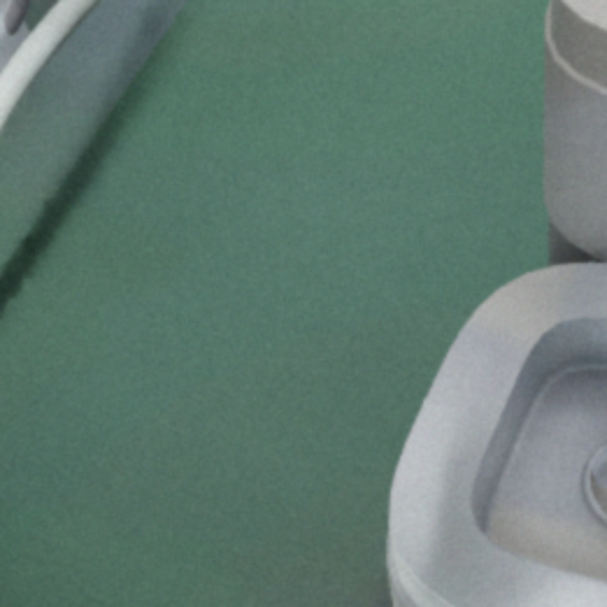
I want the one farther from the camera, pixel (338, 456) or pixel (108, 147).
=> Pixel (108, 147) is farther.
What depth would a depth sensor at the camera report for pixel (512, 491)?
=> Around 22.0 cm.
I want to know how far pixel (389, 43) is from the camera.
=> Somewhere near 60.3 cm.
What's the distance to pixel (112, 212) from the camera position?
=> It's about 56.7 cm away.
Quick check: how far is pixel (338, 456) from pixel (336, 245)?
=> Roughly 10.2 cm.
